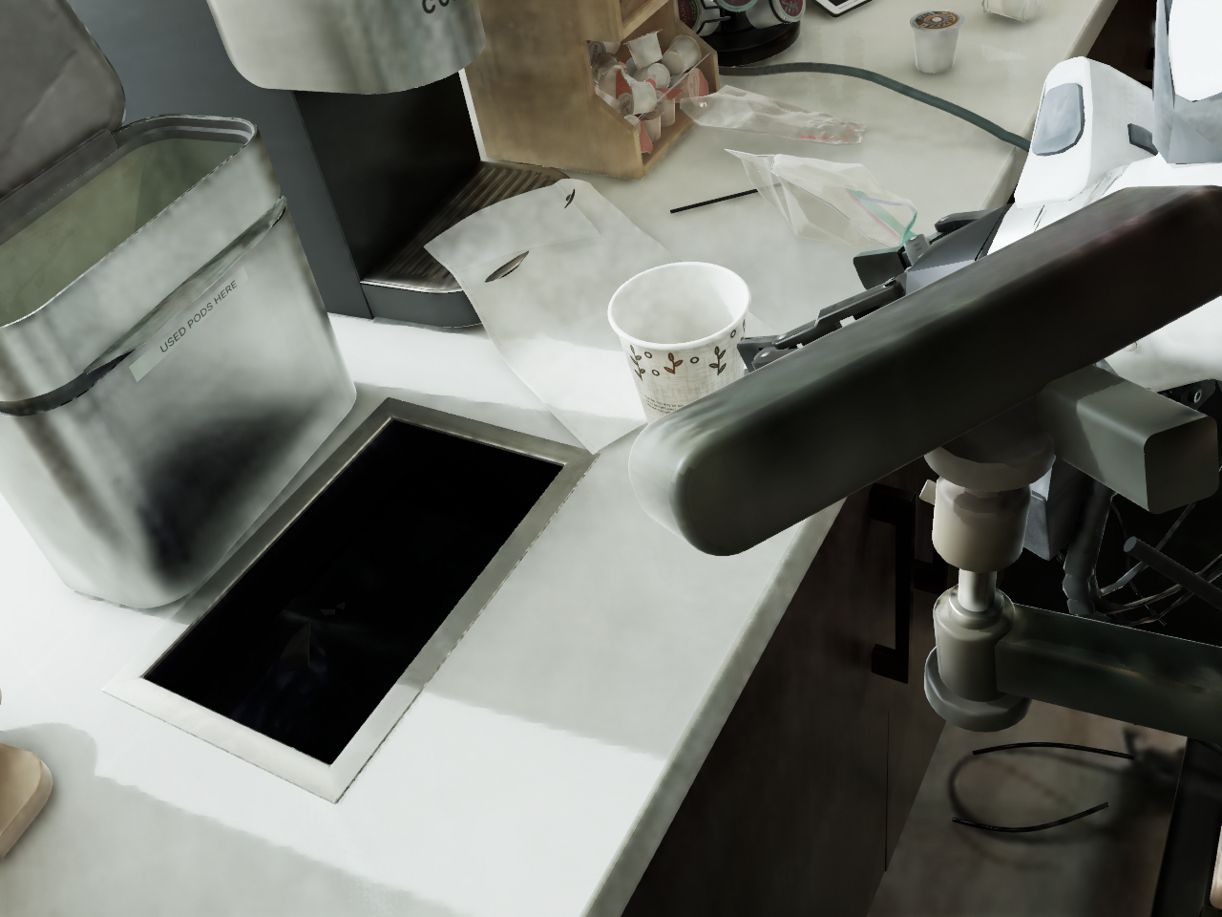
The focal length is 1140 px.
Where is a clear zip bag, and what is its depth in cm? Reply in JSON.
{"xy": [881, 214], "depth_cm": 85.4}
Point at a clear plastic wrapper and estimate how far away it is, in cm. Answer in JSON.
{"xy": [793, 124], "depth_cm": 104.0}
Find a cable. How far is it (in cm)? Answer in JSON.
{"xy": [823, 69], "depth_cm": 108.3}
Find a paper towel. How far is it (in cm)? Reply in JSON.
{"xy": [561, 316], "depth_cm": 89.0}
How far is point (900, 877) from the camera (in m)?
1.427
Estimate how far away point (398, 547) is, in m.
1.024
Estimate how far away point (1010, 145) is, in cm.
99.7
